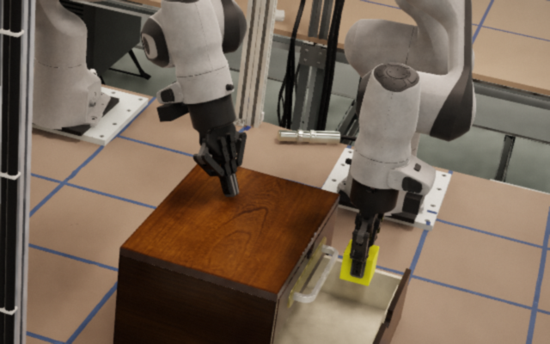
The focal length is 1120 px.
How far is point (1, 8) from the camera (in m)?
1.311
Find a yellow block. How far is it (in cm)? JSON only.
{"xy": [373, 248], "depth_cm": 181.9}
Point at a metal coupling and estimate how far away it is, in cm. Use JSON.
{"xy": [284, 137], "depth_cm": 256.3}
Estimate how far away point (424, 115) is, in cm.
173.0
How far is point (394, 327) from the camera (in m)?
1.947
